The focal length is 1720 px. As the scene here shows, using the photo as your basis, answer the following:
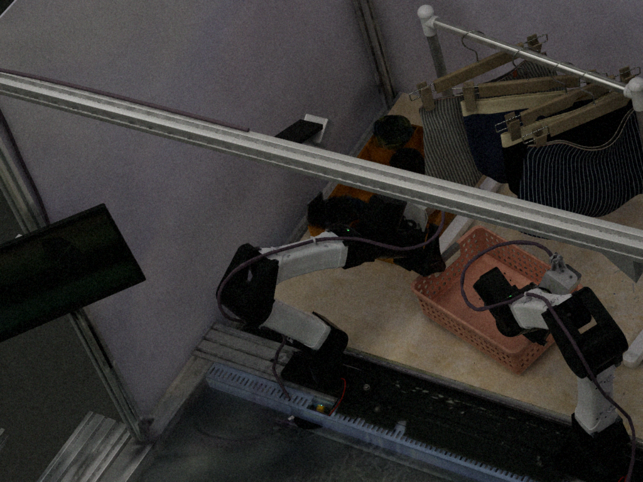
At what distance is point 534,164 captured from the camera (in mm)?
3169

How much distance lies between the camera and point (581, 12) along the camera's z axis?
346.9 cm

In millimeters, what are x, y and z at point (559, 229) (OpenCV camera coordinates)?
(302, -15, 2185)

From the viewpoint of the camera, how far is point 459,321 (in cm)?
335.0

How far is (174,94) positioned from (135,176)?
180 millimetres

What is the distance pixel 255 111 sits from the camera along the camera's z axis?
11.696ft

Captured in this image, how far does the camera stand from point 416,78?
390.4 centimetres

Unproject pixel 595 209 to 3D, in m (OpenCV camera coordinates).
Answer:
(0.525, -0.060, 3.293)

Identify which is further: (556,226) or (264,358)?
(264,358)

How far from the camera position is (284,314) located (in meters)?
3.214

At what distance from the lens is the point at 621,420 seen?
9.940 ft

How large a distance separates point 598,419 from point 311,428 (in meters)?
0.679

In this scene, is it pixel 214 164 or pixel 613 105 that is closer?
pixel 613 105

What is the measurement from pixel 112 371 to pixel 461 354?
2.250 ft

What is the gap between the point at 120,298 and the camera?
10.903ft

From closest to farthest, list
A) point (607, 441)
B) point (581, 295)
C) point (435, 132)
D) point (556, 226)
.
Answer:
point (556, 226)
point (581, 295)
point (607, 441)
point (435, 132)

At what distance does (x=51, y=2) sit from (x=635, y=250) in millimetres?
1251
